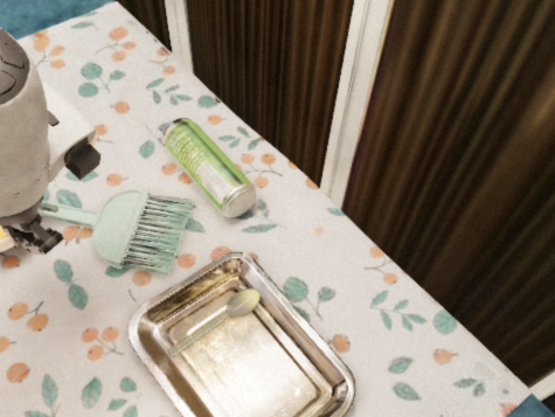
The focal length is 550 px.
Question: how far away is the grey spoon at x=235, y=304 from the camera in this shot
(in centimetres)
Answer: 69.2

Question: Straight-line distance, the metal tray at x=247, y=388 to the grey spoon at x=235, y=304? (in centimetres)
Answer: 10.8

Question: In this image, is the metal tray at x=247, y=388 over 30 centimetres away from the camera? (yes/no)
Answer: yes

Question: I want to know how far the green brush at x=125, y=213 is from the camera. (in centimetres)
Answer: 75.2

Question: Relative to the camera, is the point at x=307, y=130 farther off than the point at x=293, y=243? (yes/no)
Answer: yes

